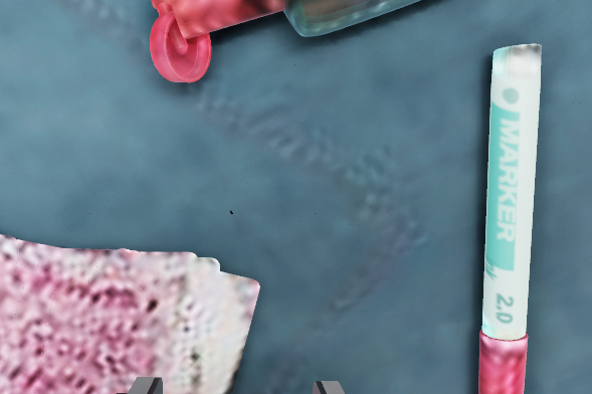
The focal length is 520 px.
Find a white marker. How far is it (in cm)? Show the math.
Location: (512, 229)
Opposite edges: (500, 339), (518, 45)
Apparent span = √((518 - 500)² + (339 - 45)²) = 295 px
Physical span ≈ 10.2 cm
Depth = focal length · physical span / apparent span = 520 · 10.2 / 295 = 18.0 cm
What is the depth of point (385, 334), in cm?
21.1
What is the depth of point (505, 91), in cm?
17.6
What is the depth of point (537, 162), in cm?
19.5
